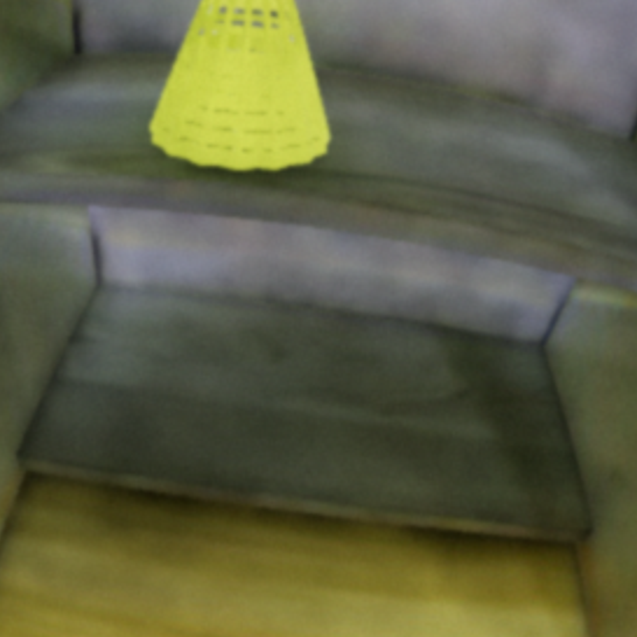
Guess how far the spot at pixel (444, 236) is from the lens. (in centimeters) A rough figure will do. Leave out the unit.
18
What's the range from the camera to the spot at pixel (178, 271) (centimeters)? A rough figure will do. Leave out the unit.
38
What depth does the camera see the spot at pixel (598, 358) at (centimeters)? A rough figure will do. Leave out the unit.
32
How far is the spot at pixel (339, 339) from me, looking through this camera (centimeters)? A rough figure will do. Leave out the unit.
36
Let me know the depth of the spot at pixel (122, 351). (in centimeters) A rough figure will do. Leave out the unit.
33
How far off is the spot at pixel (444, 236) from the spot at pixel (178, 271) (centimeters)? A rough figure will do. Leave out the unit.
24
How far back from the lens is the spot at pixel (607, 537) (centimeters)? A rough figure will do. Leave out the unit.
27
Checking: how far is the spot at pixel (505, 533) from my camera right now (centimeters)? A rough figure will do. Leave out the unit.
28
